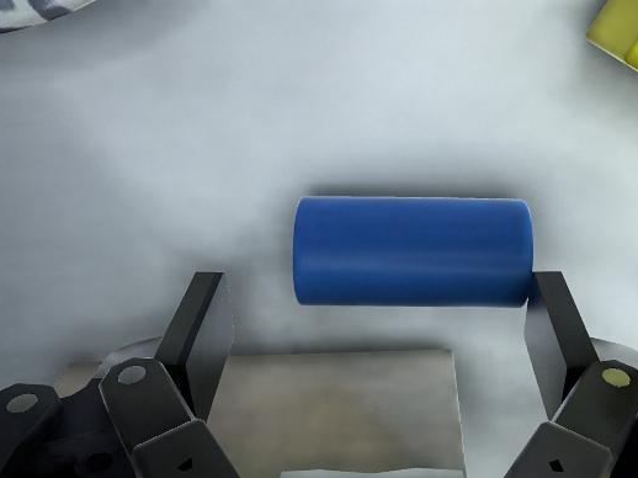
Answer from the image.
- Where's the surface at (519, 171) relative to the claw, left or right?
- Looks like right.
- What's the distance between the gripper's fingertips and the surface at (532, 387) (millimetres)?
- About 79 millimetres.
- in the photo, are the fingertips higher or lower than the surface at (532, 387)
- The fingertips are higher in the photo.
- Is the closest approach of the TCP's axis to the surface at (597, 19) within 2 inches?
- no
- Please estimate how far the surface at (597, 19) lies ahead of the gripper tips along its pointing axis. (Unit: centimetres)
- 1.4 centimetres forward.
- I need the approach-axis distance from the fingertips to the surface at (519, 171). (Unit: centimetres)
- 1.9 centimetres in the pointing direction.
